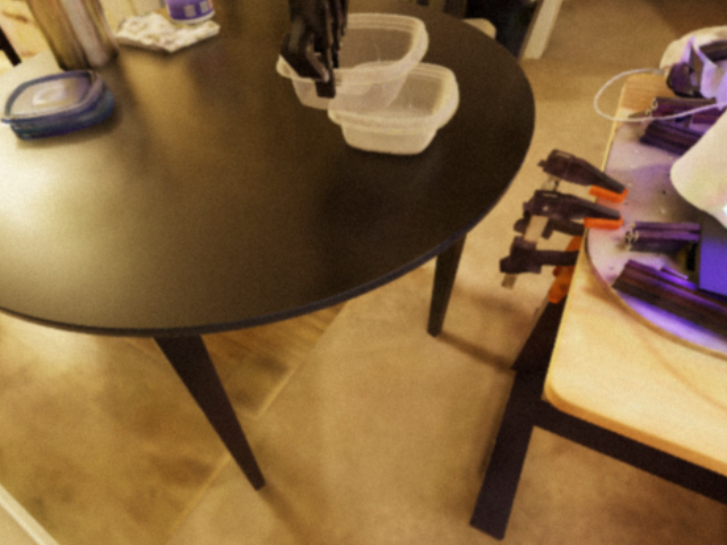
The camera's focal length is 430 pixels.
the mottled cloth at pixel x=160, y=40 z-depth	35.2 inches
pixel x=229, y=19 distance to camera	40.4 inches
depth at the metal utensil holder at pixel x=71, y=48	32.4 inches
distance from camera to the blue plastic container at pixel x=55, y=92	29.0 inches
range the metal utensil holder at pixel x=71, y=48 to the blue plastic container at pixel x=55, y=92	6.0 inches
